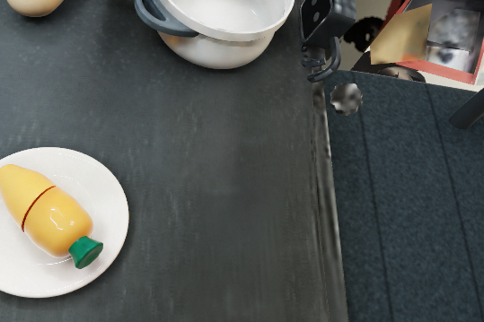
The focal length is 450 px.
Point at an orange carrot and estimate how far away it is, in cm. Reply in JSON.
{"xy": [62, 213], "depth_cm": 25.6}
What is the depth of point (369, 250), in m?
0.643
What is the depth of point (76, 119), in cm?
32.5
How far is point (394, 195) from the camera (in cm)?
69.3
